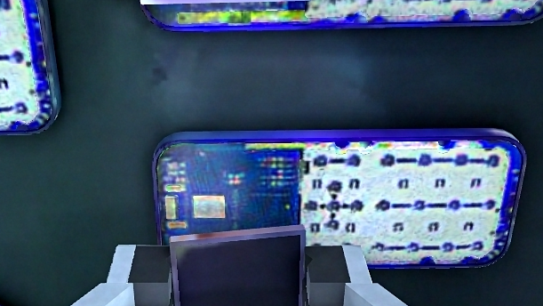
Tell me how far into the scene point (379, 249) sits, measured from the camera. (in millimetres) about 216 millimetres
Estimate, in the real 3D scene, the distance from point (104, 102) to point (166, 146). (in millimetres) about 24 millimetres
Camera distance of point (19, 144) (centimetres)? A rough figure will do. about 20 centimetres
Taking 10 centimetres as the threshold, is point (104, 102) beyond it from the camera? yes
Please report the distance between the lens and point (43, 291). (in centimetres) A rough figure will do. about 23 centimetres
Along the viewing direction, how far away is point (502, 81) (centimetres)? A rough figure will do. about 20 centimetres
